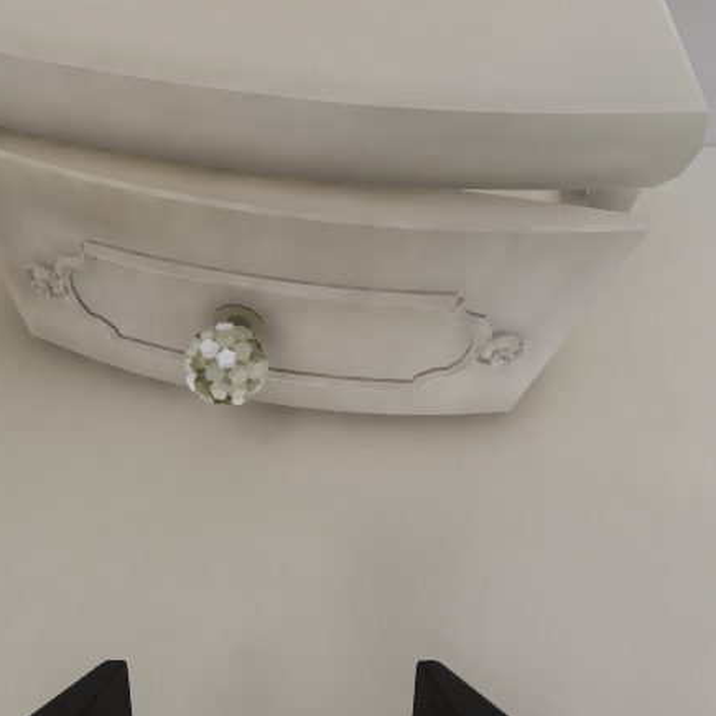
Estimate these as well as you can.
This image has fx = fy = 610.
What's the camera's distance to the point at x=247, y=302? Depth: 6.2 inches.
How much extra depth does the point at x=185, y=287 have over the point at x=56, y=173? Depth difference is 0.8 inches.
Find the real distance, not the image one, between the point at x=387, y=278 and the point at x=30, y=321. Somewhere around 5.0 inches.
What distance is the point at x=387, y=278 from the camera at? Approximately 5.8 inches.
Say the depth of the point at x=540, y=12. About 6.2 inches from the camera.
